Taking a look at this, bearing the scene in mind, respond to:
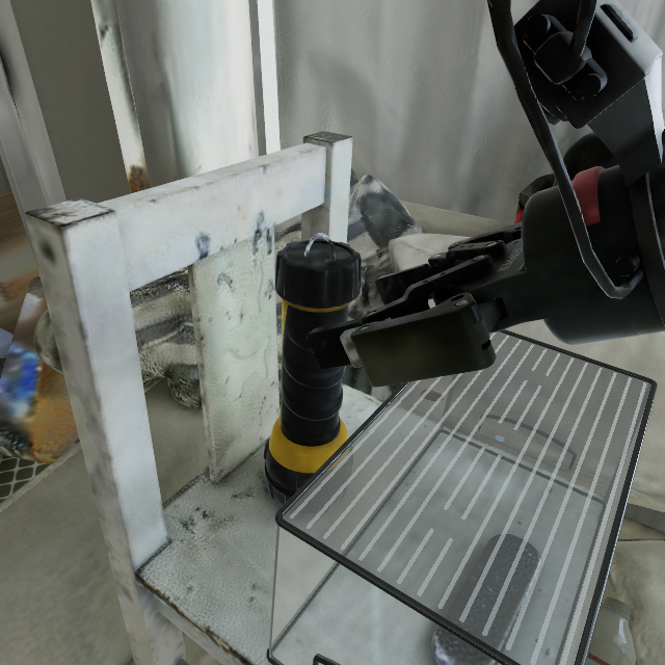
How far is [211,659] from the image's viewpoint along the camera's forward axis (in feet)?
2.00

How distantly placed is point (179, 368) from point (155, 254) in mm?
333

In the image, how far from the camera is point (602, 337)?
0.23m

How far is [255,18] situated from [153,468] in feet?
3.45

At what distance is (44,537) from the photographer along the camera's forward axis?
507 millimetres

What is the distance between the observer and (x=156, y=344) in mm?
618

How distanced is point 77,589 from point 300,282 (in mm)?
413

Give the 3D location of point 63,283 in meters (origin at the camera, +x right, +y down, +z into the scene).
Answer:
(-0.129, -0.024, 0.263)

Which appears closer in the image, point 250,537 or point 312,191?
point 250,537

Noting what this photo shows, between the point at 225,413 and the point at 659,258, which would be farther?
the point at 225,413

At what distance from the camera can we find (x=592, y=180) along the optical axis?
0.22 m

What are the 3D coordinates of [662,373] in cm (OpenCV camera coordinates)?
(31.8, 4.0, 52.7)

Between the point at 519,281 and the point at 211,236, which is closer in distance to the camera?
the point at 519,281

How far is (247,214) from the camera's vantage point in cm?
36.3

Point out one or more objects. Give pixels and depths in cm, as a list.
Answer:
- white chair (122, 243): 28.2 cm

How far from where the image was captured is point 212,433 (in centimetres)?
41.3

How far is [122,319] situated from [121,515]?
133mm

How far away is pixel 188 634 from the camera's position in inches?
15.34
